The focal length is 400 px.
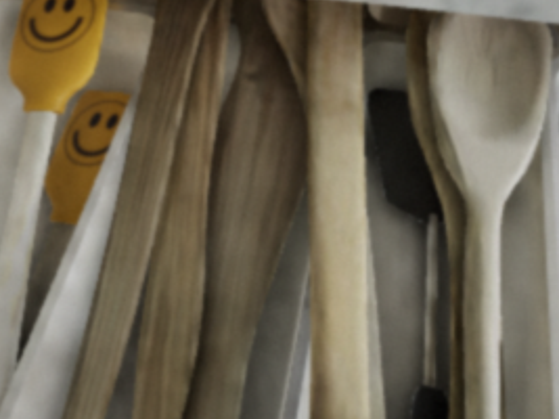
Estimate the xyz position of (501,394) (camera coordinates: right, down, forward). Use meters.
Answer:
(0.083, 0.063, 0.148)

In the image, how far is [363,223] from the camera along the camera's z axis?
142 millimetres

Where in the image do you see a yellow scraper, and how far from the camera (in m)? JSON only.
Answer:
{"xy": [53, 65], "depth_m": 0.198}

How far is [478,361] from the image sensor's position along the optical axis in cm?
13.9

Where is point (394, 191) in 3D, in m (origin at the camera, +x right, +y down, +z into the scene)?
(0.060, -0.012, 0.189)

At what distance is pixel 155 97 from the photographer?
18.0 cm

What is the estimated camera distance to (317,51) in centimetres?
15.3

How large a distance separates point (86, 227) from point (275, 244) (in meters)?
0.073

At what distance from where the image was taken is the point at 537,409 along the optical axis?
141mm

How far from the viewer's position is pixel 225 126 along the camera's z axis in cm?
18.2

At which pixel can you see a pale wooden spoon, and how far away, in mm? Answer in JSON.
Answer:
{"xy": [490, 82], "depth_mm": 142}

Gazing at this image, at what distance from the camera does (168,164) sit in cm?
17.6

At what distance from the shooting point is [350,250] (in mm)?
138

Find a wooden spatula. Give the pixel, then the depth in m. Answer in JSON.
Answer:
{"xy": [344, 407], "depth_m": 0.127}

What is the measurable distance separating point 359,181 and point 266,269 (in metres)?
0.055
